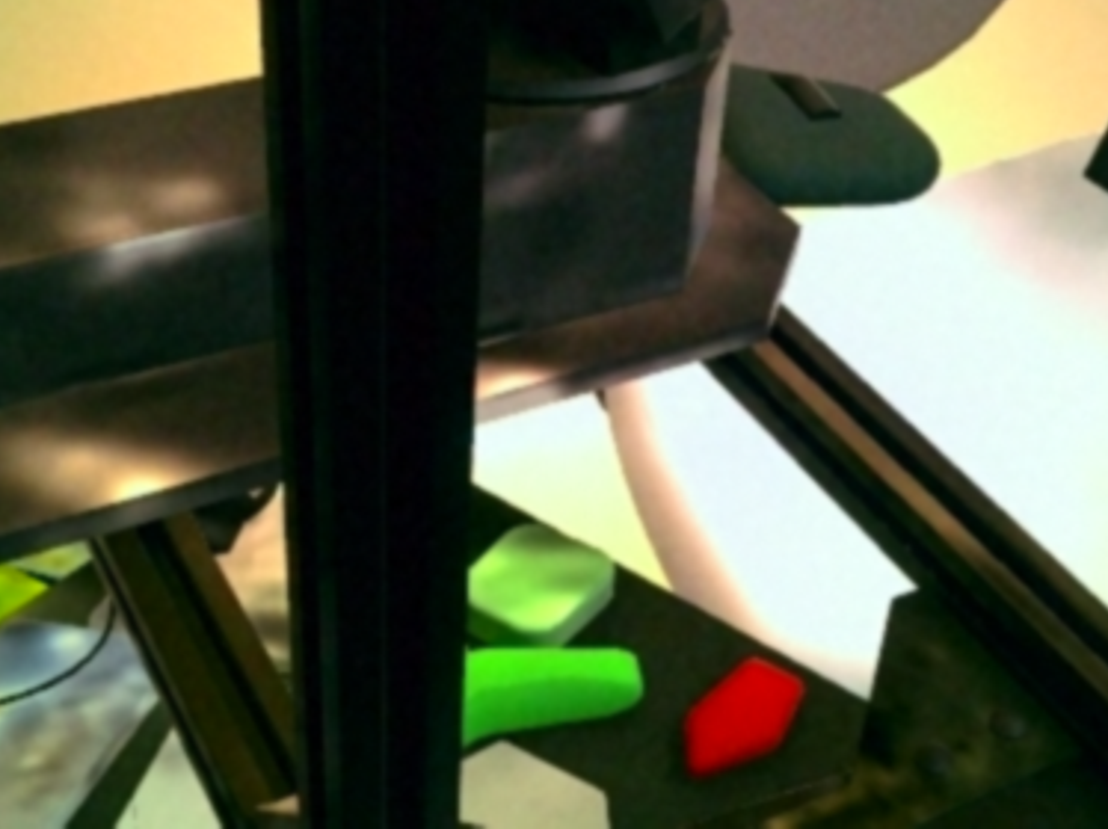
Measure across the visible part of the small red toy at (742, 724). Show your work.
True size ~ 2.6 cm
Edge pixels: (713, 692), (766, 751)
Size in pixels = sqrt((766 - 713)**2 + (751 - 692)**2) = 79 px
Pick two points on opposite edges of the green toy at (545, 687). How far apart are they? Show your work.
True size ~ 2.5 cm
Edge pixels: (537, 649), (554, 724)
Size in pixels = sqrt((554 - 537)**2 + (724 - 649)**2) = 77 px
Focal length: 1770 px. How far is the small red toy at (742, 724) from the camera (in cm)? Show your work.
Distance = focal length * true size / size in pixels = 1770 * 2.6 / 79 = 58.3 cm
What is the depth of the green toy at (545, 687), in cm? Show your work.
Distance = focal length * true size / size in pixels = 1770 * 2.5 / 77 = 57.5 cm
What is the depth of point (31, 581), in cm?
93.1
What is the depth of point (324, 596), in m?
0.238
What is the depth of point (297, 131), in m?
0.207
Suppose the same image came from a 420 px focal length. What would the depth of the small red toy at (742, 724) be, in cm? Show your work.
Distance = focal length * true size / size in pixels = 420 * 2.6 / 79 = 13.8 cm
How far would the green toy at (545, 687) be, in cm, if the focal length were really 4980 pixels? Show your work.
Distance = focal length * true size / size in pixels = 4980 * 2.5 / 77 = 161.7 cm
